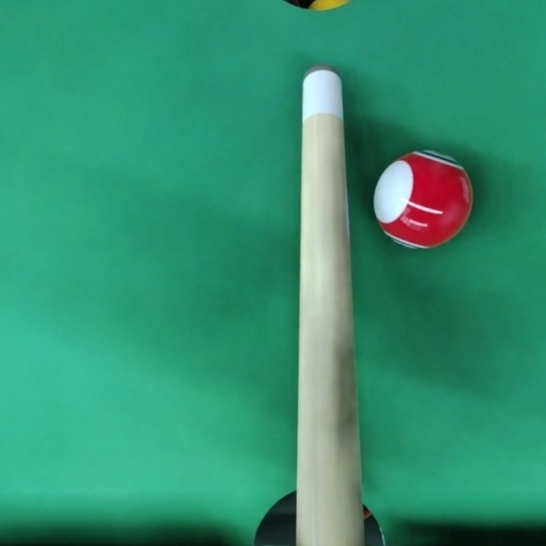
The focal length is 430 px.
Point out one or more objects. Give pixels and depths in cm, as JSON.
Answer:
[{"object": "red pool ball", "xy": [427, 192], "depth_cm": 9.9}]

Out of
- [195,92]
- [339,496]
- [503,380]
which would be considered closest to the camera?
[339,496]

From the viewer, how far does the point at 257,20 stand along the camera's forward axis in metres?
0.14

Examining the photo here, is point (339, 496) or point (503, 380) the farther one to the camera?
point (503, 380)

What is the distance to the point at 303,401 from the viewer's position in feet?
0.29

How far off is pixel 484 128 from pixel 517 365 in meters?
0.07

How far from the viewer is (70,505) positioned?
0.12 meters

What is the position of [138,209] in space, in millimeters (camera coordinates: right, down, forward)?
(-38, -18, 130)

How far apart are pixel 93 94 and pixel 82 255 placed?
0.05m

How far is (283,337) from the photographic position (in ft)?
0.40

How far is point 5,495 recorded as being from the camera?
0.12m

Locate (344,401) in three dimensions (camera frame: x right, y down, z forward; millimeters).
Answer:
(15, 26, 85)

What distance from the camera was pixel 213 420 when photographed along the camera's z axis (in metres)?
0.12

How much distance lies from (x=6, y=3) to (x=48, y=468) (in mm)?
140

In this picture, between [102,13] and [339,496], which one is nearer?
[339,496]

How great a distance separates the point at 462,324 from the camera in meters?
0.12

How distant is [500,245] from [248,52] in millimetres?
95

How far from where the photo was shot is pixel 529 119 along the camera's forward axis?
0.13m
